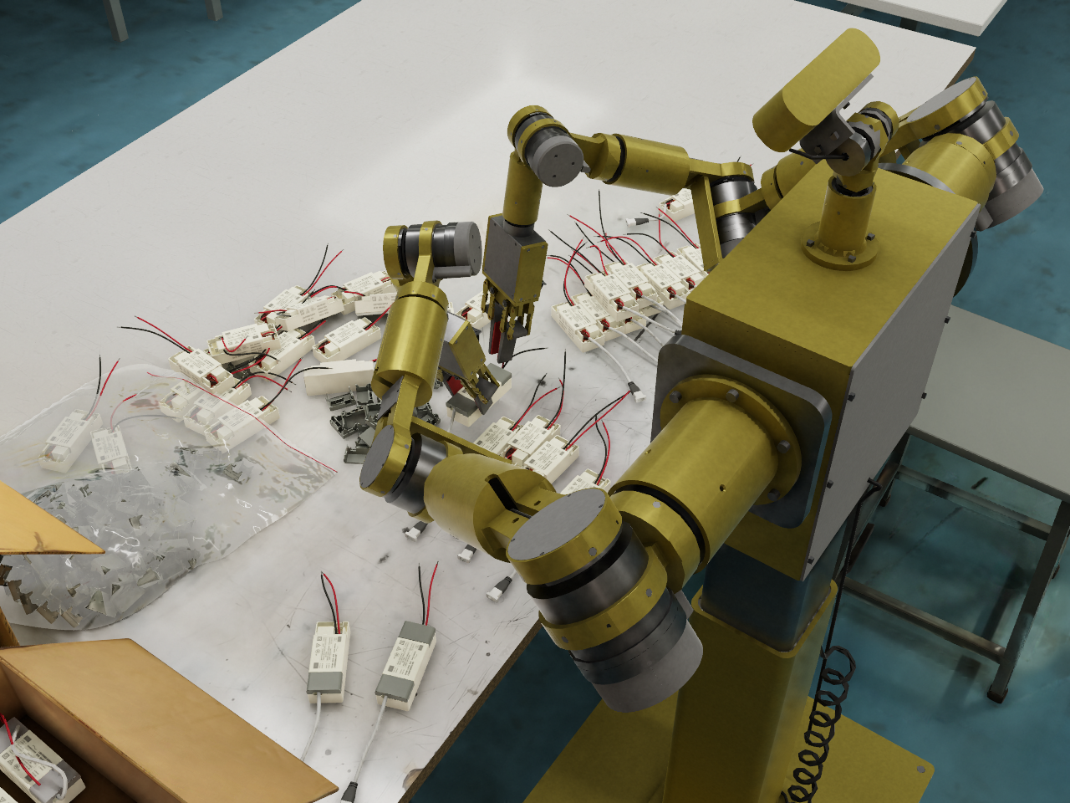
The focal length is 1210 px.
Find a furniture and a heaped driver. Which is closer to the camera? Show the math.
Furniture: at (991, 366), depth: about 215.7 cm
Heaped driver: at (231, 351), depth: about 177.9 cm
Compare the depths: 177.9 < 215.7
Answer: heaped driver
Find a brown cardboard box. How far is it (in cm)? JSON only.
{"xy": [22, 538], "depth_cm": 129.1}
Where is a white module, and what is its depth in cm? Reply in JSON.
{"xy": [330, 634], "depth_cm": 146.1}
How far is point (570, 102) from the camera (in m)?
2.415
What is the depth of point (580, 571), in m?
0.910
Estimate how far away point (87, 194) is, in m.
2.187
